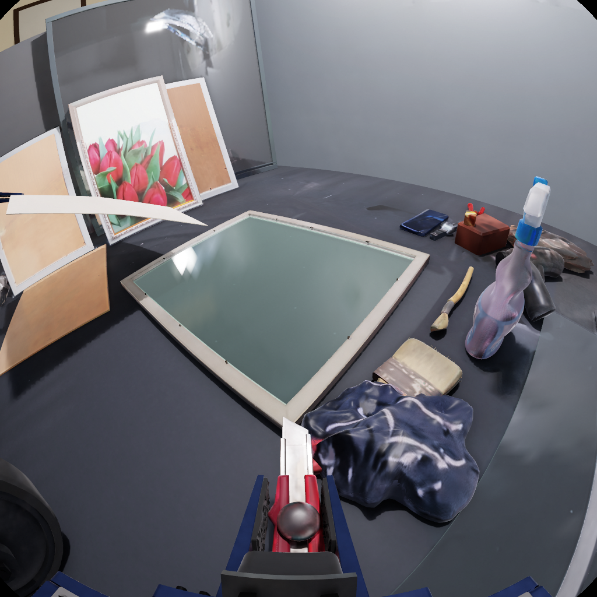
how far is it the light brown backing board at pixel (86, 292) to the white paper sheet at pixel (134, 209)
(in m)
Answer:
0.284 meters
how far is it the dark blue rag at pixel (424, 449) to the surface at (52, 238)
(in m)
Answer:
1.063 meters
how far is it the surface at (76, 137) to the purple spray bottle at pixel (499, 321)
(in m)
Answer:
1.108 meters
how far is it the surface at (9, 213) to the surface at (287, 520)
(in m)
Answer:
0.412 meters
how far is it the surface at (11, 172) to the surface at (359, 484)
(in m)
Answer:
1.214 meters
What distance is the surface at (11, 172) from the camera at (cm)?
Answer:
52.0 centimeters
